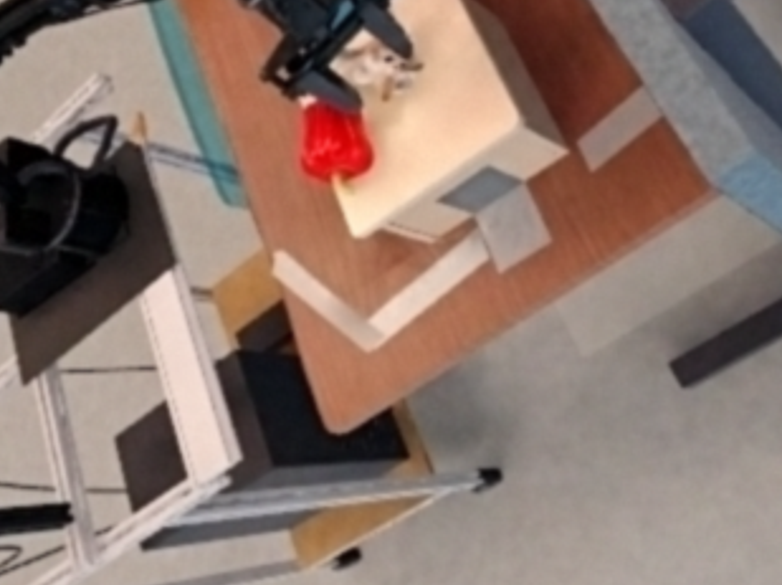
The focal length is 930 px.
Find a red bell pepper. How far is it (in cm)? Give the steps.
Pixel: (342, 148)
Endpoints: (301, 146), (371, 146)
Size in pixels = 371 - 301 = 70 px
Physical size: about 4.9 cm
Depth = focal length * physical size / size in pixels = 930 * 4.9 / 70 = 65.1 cm
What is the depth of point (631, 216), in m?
0.66
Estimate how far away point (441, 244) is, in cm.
74.1
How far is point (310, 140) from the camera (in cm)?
65.0
